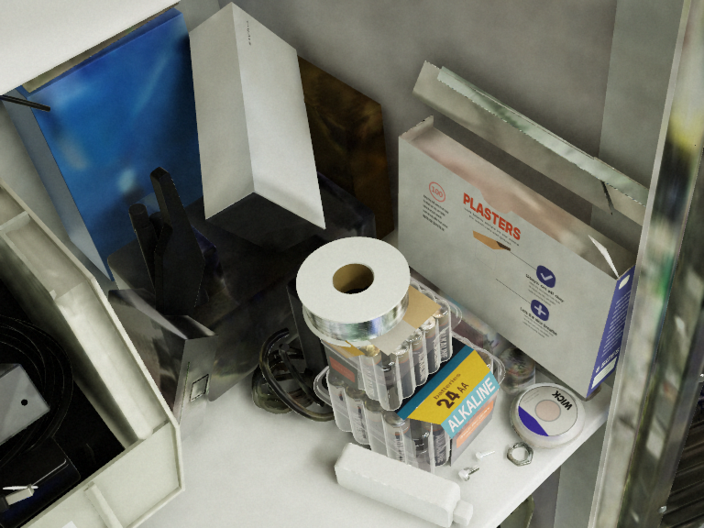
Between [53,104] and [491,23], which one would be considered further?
[53,104]

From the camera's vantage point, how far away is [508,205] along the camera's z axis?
18.79 inches

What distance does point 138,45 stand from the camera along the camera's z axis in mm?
565

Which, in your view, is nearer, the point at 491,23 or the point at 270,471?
the point at 491,23

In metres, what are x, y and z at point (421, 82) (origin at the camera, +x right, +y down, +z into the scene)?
(0.039, -0.102, 0.506)

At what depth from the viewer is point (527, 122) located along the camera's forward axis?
455mm

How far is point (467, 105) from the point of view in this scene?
1.595 feet

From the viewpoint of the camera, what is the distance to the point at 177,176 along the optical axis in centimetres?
64.3

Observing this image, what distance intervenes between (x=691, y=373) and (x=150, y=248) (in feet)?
0.960

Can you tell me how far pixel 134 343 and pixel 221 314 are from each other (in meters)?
0.054

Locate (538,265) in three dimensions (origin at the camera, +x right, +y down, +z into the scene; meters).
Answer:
(0.097, 0.001, 0.471)

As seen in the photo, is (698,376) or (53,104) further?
(53,104)

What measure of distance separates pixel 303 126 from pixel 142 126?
11.3 cm

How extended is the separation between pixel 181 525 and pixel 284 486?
6.3cm

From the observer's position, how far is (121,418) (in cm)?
46.9

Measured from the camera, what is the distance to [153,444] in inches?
18.18

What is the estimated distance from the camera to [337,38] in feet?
1.873

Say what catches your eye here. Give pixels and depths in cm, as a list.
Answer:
- white spool (385, 279): 47.1 cm
- small battery pack (413, 353): 46.9 cm
- black coiled cable (43, 341): 48.8 cm
- small white block (398, 484): 49.4 cm
- white printed box (561, 264): 45.6 cm
